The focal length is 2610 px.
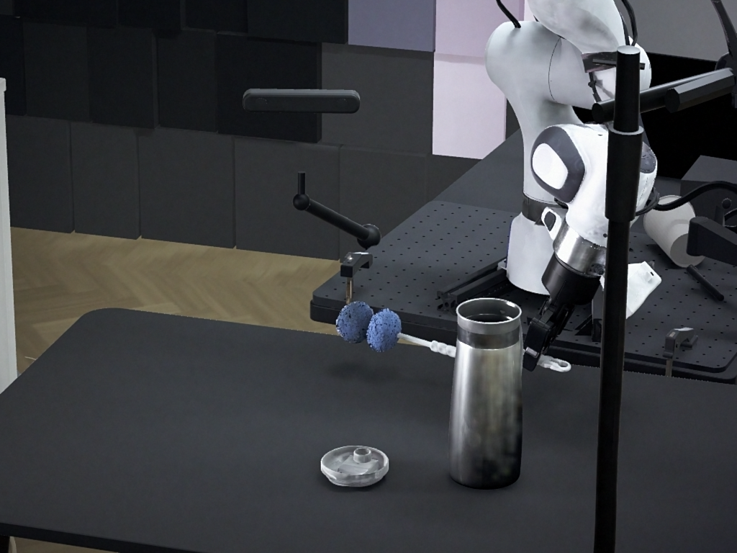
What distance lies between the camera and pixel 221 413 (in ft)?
11.614

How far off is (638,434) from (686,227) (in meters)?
0.641

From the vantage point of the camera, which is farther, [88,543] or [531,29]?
[531,29]

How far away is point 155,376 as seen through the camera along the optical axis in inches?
143.75

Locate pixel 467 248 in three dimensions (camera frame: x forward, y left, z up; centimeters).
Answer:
(411.1, -15.6, 4.5)

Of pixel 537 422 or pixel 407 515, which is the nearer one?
pixel 407 515

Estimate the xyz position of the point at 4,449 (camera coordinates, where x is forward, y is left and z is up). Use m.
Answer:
(3.432, 0.479, -0.228)

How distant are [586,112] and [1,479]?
148.0cm

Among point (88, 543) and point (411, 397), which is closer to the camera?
point (88, 543)

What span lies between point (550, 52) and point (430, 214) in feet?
1.869

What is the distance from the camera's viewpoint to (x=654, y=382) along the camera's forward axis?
11.955 ft

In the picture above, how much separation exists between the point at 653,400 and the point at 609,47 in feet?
1.609

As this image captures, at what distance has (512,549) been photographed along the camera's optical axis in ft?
10.443

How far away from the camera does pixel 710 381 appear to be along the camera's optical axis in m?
3.685

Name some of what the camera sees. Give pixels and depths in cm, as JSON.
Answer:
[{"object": "bottle brush", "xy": [347, 323], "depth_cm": 364.3}, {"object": "translucent round lid", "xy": [360, 464], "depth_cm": 337.3}, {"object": "silver thermos flask", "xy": [491, 443], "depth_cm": 330.3}]

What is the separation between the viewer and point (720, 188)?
3996 mm

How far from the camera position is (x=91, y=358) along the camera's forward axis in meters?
3.708

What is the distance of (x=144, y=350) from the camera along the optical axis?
12.261 ft
